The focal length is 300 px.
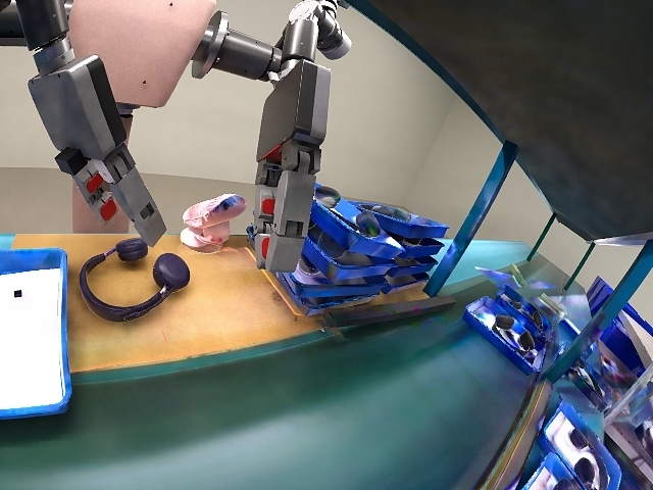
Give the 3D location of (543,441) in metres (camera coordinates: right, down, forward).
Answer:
(0.455, 0.413, 0.407)

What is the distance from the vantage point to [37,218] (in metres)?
1.341

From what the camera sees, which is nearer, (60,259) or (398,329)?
(60,259)

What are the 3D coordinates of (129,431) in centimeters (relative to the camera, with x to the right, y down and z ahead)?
(-22.7, 21.4, 24.1)

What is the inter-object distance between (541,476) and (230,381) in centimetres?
60.5

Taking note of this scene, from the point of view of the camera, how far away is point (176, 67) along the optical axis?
0.451 m

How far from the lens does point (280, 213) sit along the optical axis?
0.327 meters

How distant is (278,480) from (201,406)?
0.437ft

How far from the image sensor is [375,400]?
0.437 m

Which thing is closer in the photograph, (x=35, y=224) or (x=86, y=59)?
(x=86, y=59)

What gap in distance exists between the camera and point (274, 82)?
60.8 cm

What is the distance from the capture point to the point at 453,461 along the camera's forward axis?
0.357 meters

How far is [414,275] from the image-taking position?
92.1 centimetres

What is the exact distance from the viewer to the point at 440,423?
1.405 ft

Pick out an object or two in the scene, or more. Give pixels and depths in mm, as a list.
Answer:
- blue tray [37,260]: 334 mm
- black headset [179,274]: 461 mm

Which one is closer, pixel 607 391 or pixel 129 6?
pixel 129 6

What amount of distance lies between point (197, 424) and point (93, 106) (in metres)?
0.374

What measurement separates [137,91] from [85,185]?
0.740 feet
